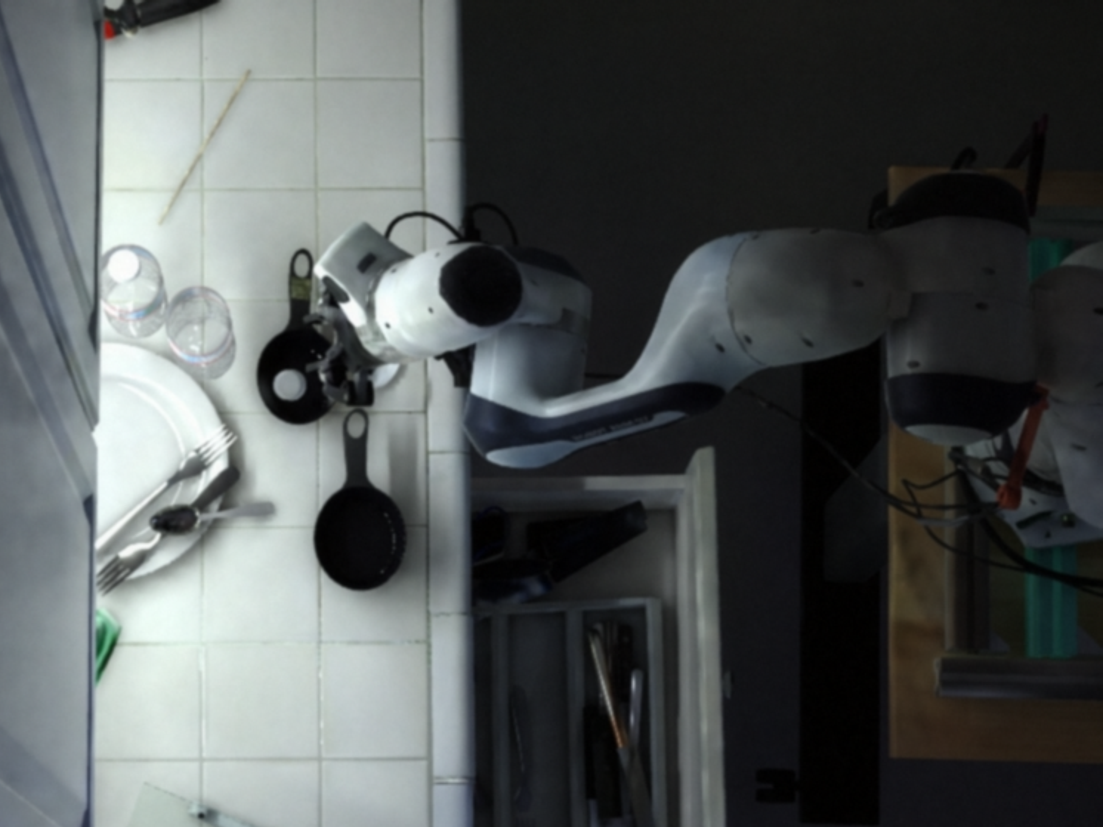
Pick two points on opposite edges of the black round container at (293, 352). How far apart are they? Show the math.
Real size ≈ 14.5 cm
Edge pixels: (289, 273), (297, 424)
Size in pixels = √((297 - 289)² + (424 - 273)²) = 151 px
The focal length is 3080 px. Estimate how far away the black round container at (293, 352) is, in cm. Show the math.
Depth = focal length × real size / size in pixels = 3080 × 14.5 / 151 = 295.8 cm
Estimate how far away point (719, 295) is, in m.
2.454
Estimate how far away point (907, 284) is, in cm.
241.6
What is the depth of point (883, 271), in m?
2.410
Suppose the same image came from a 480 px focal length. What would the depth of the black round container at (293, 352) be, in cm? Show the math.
Depth = focal length × real size / size in pixels = 480 × 14.5 / 151 = 46.1 cm
